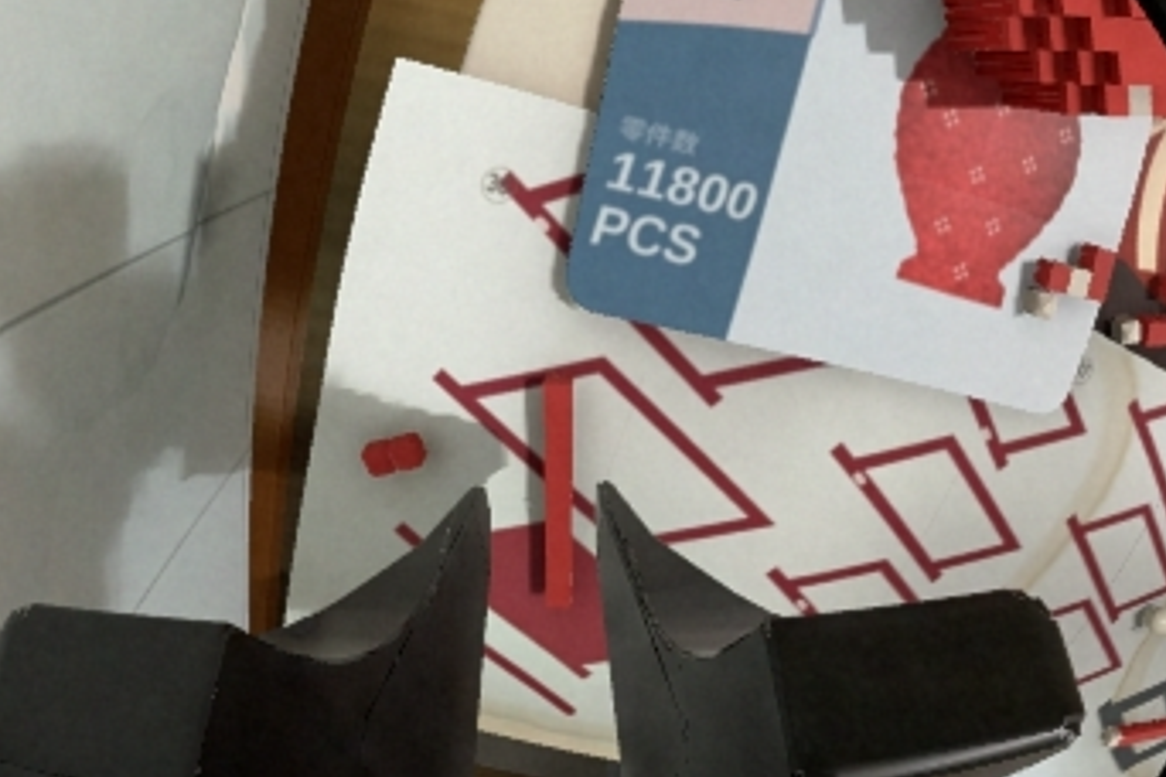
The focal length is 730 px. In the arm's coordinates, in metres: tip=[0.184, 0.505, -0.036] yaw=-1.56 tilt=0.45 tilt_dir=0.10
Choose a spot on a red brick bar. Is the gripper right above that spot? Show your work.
Red brick bar: pixel (557, 454)
Going straight down, the gripper lands at: (546, 412)
Gap right in the picture ≈ 0.002 m
Gap up in the picture ≈ -0.011 m
Picture right, in the arm's axes = (cos(yaw), sin(yaw)) = (cos(-1.56), sin(-1.56)) = (0.011, -1.000)
Picture up, in the arm's axes = (-sin(yaw), cos(yaw)) = (1.000, 0.011)
Move = gap right × picture right + gap up × picture up = 0.002 × (0.011, -1.000) + (-0.011) × (1.000, 0.011) = (-0.011, -0.002) m
New position = tip + move = (0.184, 0.505) + (-0.011, -0.002) = (0.173, 0.503) m
Distance to move = √((-0.011)² + (-0.002)²) = 0.011 m
Lined up (within 0.02 m)? 0.011 < 0.02, so yes
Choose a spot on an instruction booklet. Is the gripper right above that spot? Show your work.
Instruction booklet: pixel (816, 11)
Going straight down, the gripper lands at: (546, 412)
Gap right in the picture ≈ 0.063 m
Gap up in the picture ≈ 0.094 m
Picture right, in the arm's axes = (cos(yaw), sin(yaw)) = (cos(-1.56), sin(-1.56)) = (0.011, -1.000)
Picture up, in the arm's axes = (-sin(yaw), cos(yaw)) = (1.000, 0.011)
Move = gap right × picture right + gap up × picture up = 0.063 × (0.011, -1.000) + 0.094 × (1.000, 0.011) = (0.095, -0.062) m
New position = tip + move = (0.184, 0.505) + (0.095, -0.062) = (0.279, 0.443) m
Distance to move = √(0.095² + (-0.062)²) = 0.113 m
Lined up (within 0.02 m)? 0.113 ≥ 0.02, so no
